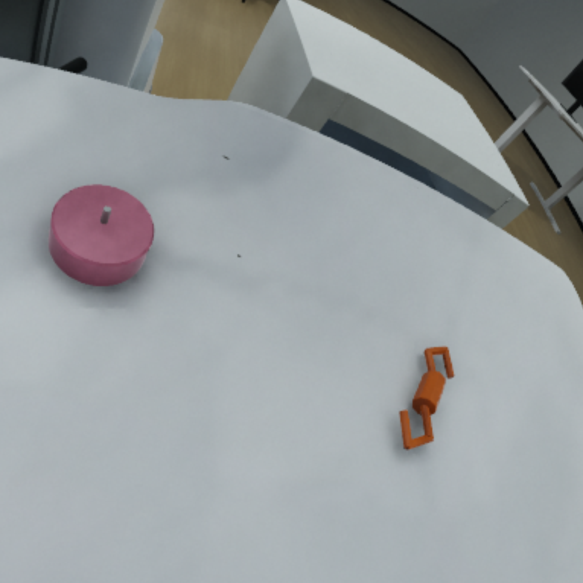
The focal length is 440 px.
Estimate the true distance between the candle seen at (81, 245) and the orange hooked cylinder seen at (426, 408). -> 150 millimeters
What distance separates the orange hooked cylinder seen at (426, 408) from the camera? -> 178 millimeters
What distance separates the candle seen at (81, 245) from the camera? -> 124 millimeters
Depth of the spot at pixel (423, 524) from the viewer? -> 157 millimeters
